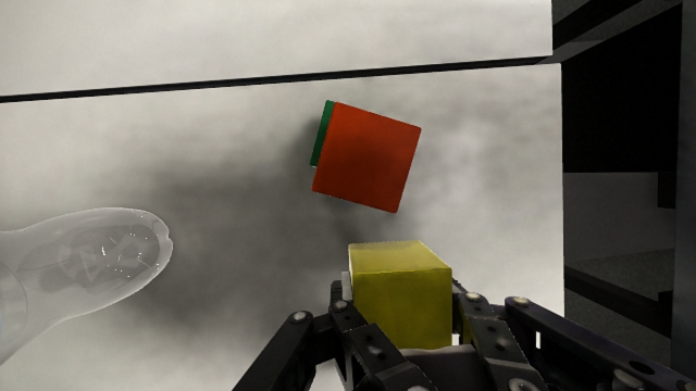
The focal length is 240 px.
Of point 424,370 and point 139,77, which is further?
point 139,77

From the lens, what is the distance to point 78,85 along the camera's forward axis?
20.8 centimetres

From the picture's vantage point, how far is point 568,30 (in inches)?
15.39

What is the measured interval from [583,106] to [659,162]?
129 millimetres

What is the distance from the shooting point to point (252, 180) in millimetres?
224

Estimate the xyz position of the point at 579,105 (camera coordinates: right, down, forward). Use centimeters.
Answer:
(37.3, -14.5, 38.7)

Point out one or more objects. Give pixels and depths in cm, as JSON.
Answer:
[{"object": "red cube", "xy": [378, 160], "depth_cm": 13.0}, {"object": "bottle", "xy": [35, 276], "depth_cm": 11.9}]

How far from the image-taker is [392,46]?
222mm

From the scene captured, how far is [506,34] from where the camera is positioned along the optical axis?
0.228 m

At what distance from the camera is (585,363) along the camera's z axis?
87mm

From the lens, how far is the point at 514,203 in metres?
0.243

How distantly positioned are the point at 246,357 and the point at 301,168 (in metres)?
0.196

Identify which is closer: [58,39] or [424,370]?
[424,370]

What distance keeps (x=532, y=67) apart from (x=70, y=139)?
430mm

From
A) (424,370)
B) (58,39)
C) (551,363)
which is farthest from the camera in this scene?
(58,39)

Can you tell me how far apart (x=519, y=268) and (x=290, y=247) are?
23.6 cm

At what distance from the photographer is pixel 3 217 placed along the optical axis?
213mm

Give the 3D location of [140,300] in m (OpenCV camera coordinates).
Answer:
(-0.196, 0.099, 0.227)
